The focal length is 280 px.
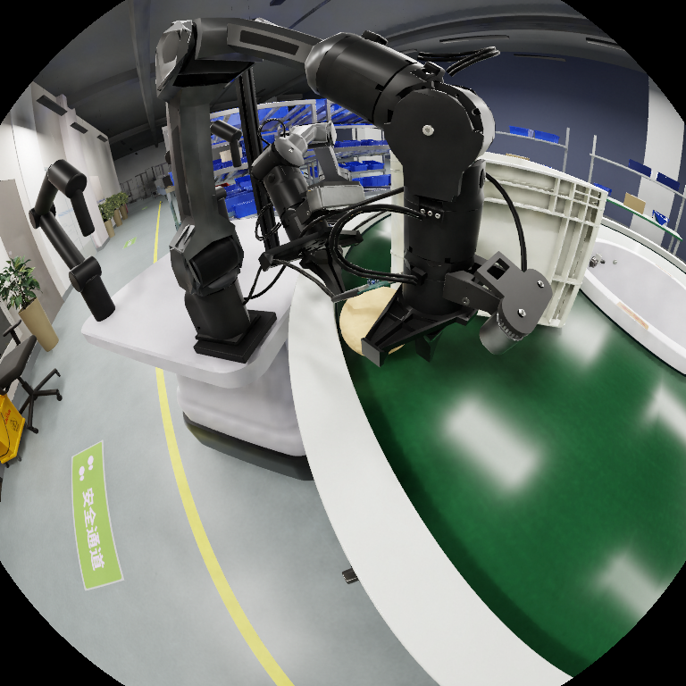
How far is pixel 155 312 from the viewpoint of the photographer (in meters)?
0.544

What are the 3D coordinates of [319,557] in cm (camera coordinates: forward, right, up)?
(77.0, -8.2, -74.4)

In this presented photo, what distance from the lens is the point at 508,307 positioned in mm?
156

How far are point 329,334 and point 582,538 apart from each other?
0.359 meters

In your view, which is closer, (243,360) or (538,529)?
(538,529)

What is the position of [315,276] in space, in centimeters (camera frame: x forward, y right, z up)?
(44.3, -4.4, 10.8)

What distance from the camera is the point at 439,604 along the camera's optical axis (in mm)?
119

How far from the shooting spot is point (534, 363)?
315mm

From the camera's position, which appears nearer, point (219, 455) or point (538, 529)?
point (538, 529)

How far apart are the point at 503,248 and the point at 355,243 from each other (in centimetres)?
21.5

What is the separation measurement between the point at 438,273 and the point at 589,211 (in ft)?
0.955

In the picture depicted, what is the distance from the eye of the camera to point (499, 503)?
196 millimetres

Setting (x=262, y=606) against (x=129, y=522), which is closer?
(x=262, y=606)

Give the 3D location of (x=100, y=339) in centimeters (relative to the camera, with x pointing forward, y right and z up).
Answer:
(50.2, -59.0, 0.8)

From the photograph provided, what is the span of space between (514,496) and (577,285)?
30.0 cm

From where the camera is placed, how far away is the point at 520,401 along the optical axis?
27.5 cm

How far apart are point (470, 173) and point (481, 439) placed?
0.238 meters

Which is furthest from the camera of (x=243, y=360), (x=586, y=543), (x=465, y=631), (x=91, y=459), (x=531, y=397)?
(x=91, y=459)

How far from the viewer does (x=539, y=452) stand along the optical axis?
225mm

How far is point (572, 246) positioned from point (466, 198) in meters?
0.274

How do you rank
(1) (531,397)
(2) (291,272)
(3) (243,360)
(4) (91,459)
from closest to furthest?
(1) (531,397)
(3) (243,360)
(2) (291,272)
(4) (91,459)

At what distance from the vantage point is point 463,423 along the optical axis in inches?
10.46

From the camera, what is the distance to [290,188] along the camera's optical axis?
327 millimetres
